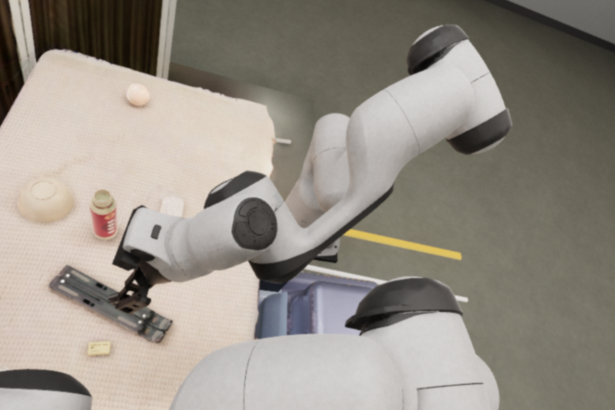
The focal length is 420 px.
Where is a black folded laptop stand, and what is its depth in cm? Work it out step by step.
Pixel: (82, 283)
Edge pixels: (56, 275), (165, 333)
Span in the image = √((165 − 56)² + (333 − 275)²) = 123 px
True span ≈ 27.1 cm
Distance = focal length × true span ÷ span in the image = 420 × 27.1 ÷ 123 = 92.5 cm
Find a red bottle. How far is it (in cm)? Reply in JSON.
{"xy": [100, 227], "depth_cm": 95.8}
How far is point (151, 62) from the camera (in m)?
1.81
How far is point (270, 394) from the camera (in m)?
0.31
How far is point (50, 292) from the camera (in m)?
0.92
